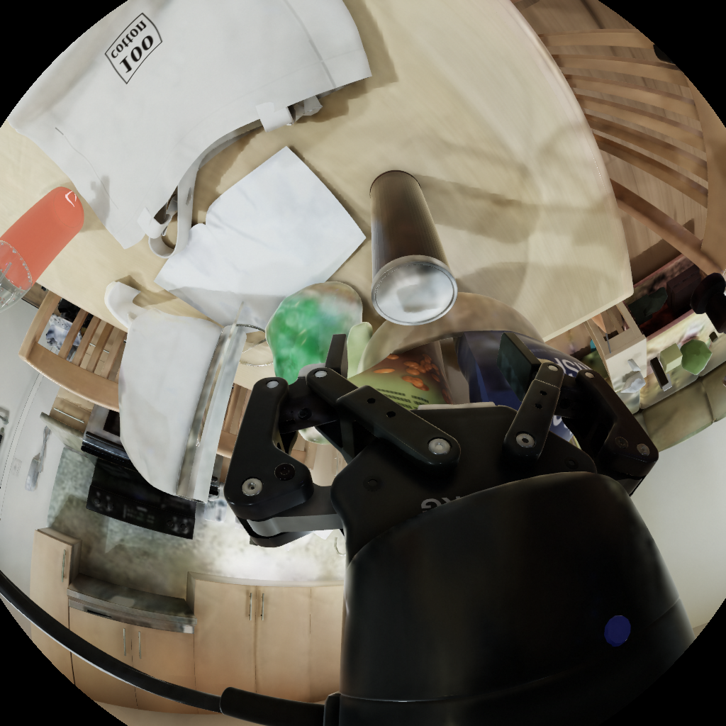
1. Would the chair seen at (x=54, y=364) be farther from the viewpoint than the spot at (x=152, y=268)? (yes/no)
Yes.
2. How far do you reckon the dark brown cylindrical container seen at (x=391, y=218) is from the chair seen at (x=54, y=364)?
80.3 centimeters.
3. Tell me the distance between the camera and the white sheet seen at (x=281, y=219).
30.6 centimeters.
4. Of the two, the spot at (x=119, y=448) and the spot at (x=244, y=84), which one is farther back?
The spot at (x=119, y=448).
5. Let me know the depth of the dark brown cylindrical container seen at (x=391, y=218).
20.2 centimeters.
6. closer to camera: the spot at (x=358, y=130) or the spot at (x=142, y=363)?
The spot at (x=358, y=130).
7. For this image, determine the depth of the spot at (x=602, y=316).
142.4 centimeters.
8. In the actual world, the spot at (x=602, y=316) is how far from the white sheet seen at (x=281, y=219)?
195.0 centimeters.
